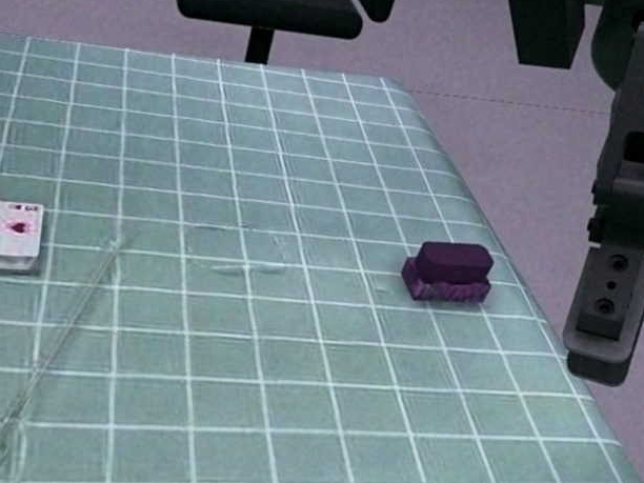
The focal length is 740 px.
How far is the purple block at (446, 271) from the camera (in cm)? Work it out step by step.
True span ~ 6.6 cm
Edges: (402, 270), (488, 273)
Apparent span = sqrt((488 - 402)**2 + (273 - 270)**2) = 86 px
Distance = focal length * true span / apparent span = 740 * 6.6 / 86 = 56.8 cm
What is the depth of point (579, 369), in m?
0.285
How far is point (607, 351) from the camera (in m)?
0.249
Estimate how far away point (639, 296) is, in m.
0.250
